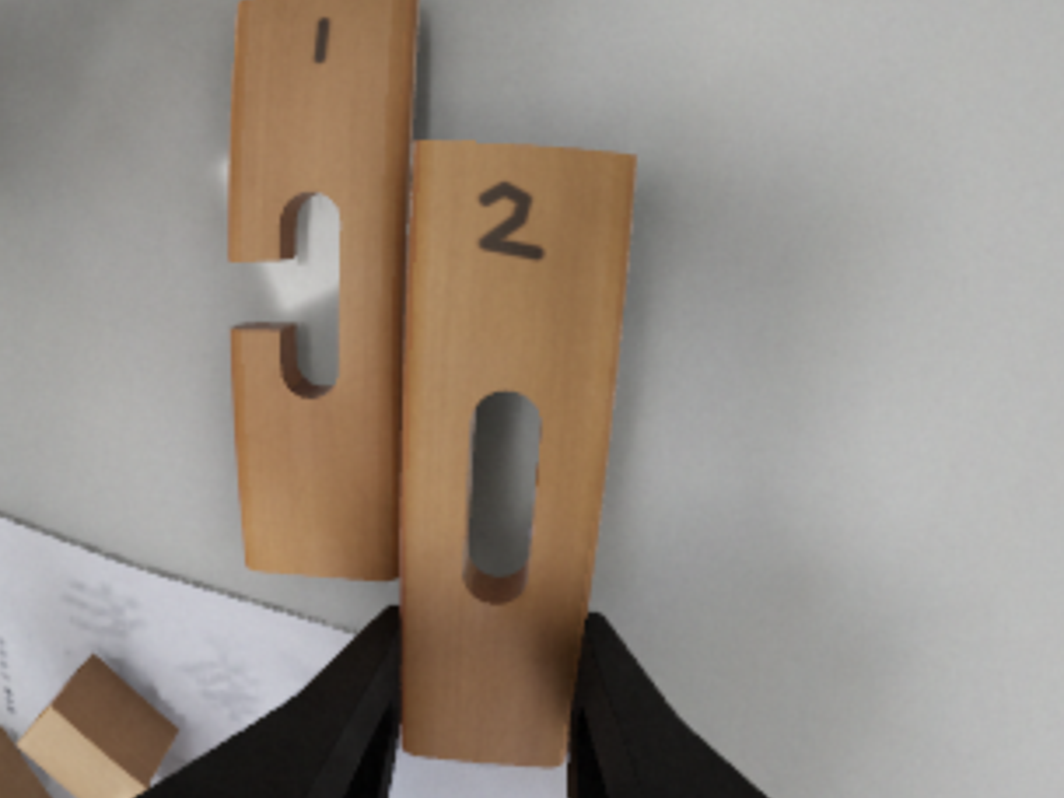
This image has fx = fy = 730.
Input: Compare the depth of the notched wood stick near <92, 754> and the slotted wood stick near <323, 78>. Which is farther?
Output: The notched wood stick.
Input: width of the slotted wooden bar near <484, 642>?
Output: 0.027 meters.
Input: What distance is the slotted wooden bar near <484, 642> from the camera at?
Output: 0.104 meters.
